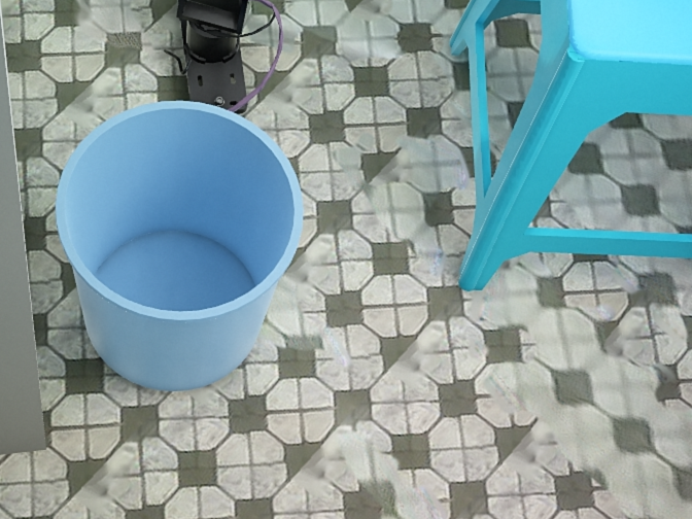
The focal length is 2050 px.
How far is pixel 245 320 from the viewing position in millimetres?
2232

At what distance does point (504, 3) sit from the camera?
8.269 feet

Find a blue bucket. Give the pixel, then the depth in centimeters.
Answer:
(149, 196), 238.5 centimeters

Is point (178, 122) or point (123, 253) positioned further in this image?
point (123, 253)

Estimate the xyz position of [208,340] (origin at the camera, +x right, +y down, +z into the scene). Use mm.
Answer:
(-149, 88, 2225)

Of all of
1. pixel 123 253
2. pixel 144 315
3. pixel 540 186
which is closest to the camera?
pixel 144 315

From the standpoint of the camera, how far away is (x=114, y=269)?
95.69 inches

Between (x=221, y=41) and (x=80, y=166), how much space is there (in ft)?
1.157

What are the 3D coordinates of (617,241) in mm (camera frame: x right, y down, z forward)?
(316, -21, 2387)

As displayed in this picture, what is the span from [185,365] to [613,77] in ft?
1.884

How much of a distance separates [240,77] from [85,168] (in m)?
0.358

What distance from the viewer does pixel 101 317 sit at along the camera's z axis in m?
2.233

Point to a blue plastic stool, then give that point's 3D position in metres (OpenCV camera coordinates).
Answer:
[642, 42], at (0.302, -0.221, 2.092)

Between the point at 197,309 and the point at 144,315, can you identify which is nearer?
the point at 144,315

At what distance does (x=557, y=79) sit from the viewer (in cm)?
211.9

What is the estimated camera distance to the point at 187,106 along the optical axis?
224.3 cm

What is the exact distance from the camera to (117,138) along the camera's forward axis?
2250 mm

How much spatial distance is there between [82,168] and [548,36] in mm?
521

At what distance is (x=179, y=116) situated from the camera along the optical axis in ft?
7.400
